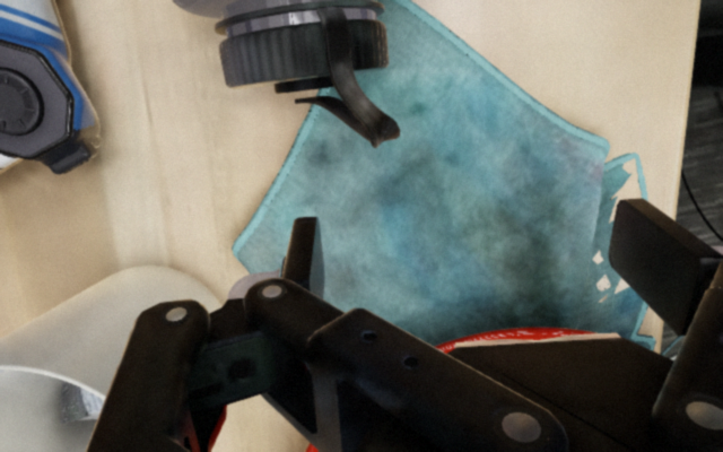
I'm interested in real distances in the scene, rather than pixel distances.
Compute the norm of the vector from the spot at (428, 84) to the spot at (297, 233). -> roughly 13.9 cm
Between the spot at (297, 233) and the spot at (534, 188), how much farther out is the latter? -> roughly 11.9 cm
Depth reading at the spot at (278, 383)? -> roughly 11.2 cm
